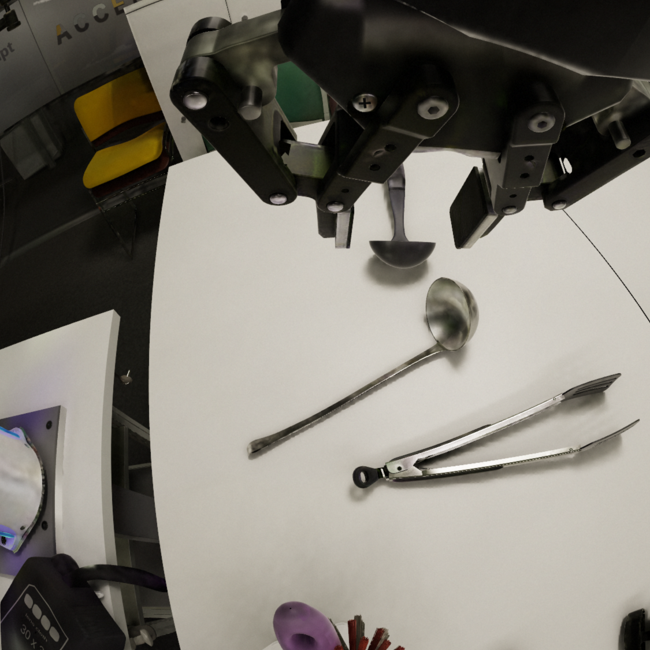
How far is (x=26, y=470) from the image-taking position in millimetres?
356

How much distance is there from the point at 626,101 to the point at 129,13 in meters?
1.658

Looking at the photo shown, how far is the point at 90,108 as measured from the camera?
1.338 metres

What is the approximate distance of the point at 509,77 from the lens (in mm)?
59

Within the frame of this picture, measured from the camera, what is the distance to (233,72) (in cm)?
6.7

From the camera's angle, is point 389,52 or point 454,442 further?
point 454,442

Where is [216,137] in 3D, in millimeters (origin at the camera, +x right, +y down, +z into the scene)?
(-27, -45, 79)

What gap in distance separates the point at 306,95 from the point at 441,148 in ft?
4.666

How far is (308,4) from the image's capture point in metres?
0.047

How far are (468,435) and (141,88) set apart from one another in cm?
190.2

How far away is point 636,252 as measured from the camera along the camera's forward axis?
493mm

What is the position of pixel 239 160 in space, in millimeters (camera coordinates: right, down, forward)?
(-23, -43, 90)

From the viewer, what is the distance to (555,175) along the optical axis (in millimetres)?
105

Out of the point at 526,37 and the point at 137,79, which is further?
the point at 137,79

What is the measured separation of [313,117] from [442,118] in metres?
1.472

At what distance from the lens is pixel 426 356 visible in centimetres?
44.3

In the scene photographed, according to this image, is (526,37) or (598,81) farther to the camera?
(598,81)
